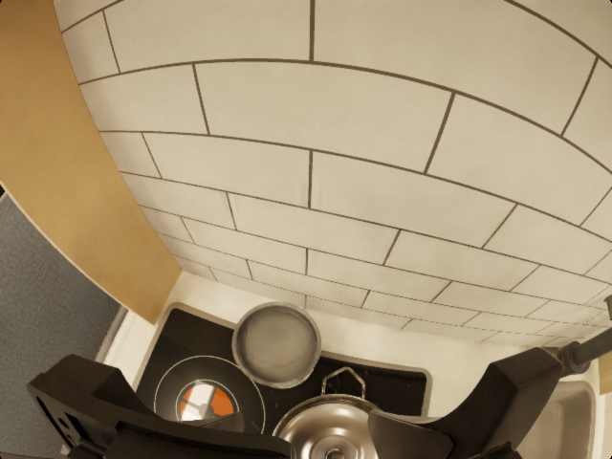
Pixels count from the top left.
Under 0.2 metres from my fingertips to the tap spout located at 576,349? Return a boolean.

false

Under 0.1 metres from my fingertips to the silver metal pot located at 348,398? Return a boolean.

true

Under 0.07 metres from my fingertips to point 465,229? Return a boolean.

false

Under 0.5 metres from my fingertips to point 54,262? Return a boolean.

true

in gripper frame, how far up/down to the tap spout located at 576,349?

down by 0.019 metres

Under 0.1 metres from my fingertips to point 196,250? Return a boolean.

false

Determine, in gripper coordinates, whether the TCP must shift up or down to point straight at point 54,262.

up

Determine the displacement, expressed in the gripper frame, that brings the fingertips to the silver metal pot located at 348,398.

right by 0.033 metres, down by 0.026 metres, forward by 0.042 metres

